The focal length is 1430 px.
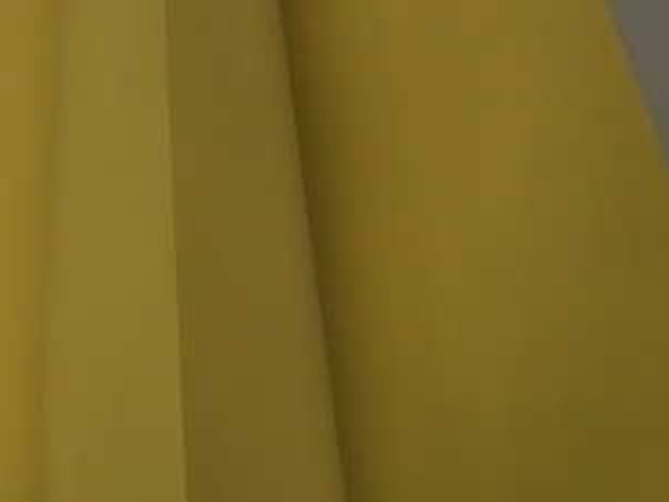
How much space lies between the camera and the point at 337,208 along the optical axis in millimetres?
94

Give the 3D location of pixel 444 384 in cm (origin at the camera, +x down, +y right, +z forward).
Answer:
(0.9, 0.8, 9.9)

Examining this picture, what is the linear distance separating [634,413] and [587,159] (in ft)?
0.060

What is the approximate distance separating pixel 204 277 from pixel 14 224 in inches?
0.99

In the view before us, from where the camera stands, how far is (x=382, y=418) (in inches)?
3.88

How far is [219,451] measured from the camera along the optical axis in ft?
0.242

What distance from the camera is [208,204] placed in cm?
7.5

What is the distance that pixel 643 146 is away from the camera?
9.5cm

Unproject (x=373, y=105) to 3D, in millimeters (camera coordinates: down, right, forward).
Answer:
(-9, 2, 94)

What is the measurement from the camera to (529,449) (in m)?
0.101

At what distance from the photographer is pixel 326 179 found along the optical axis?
0.308 ft

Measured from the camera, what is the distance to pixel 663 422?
101mm

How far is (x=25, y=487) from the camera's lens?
97 mm

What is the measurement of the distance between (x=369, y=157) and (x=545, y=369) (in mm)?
19

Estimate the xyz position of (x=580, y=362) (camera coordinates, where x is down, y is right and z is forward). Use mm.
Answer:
(8, 17, 99)

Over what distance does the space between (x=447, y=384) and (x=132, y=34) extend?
0.036 metres
